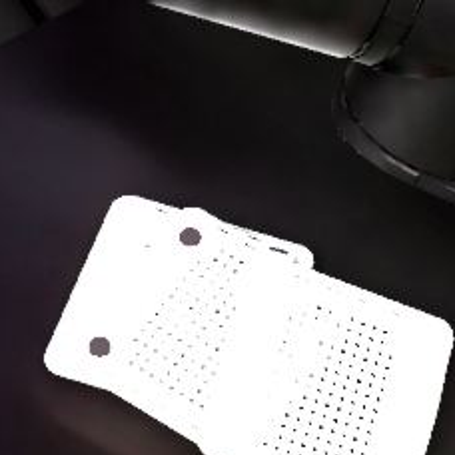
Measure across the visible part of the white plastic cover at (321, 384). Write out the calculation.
True size ≈ 10.2 cm
Opposite edges: (223, 351), (434, 422)
Size in the image = √((434 - 223)² + (422 - 351)²) = 223 px
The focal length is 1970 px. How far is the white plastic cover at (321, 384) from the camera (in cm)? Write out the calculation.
Depth = focal length · true size / size in the image = 1970 · 10.2 / 223 = 90.1 cm
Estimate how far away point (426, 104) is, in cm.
74.0
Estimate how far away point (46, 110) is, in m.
0.98
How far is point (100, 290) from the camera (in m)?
0.92
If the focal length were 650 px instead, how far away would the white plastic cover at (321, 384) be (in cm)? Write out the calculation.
Depth = focal length · true size / size in the image = 650 · 10.2 / 223 = 29.7 cm
